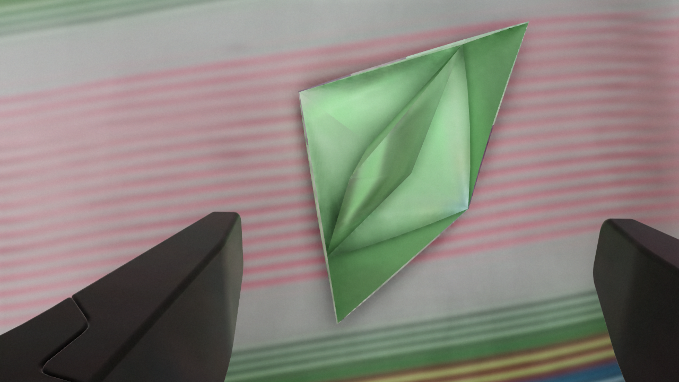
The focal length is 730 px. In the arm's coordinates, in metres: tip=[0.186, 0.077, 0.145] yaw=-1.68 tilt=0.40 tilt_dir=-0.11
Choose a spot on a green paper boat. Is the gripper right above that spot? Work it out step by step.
Green paper boat: pixel (421, 123)
Where the gripper would land: (391, 217)
Gap right in the image: about 0.007 m
Gap up in the image: about 0.022 m
Image right, in the arm's axes = (cos(yaw), sin(yaw)) = (cos(-1.68), sin(-1.68)) = (-0.109, -0.994)
Image up, in the arm's axes = (-sin(yaw), cos(yaw)) = (0.994, -0.109)
Move = gap right * image right + gap up * image up = 0.007 * (-0.109, -0.994) + 0.022 * (0.994, -0.109) = (0.021, -0.009) m
Goal = tip + move = (0.186, 0.077) + (0.021, -0.009) = (0.207, 0.068) m
Distance to move = sqrt(0.021^2 + (-0.009)^2) = 0.023 m
Lined up (within 0.02 m)? 0.023 >= 0.02, so no
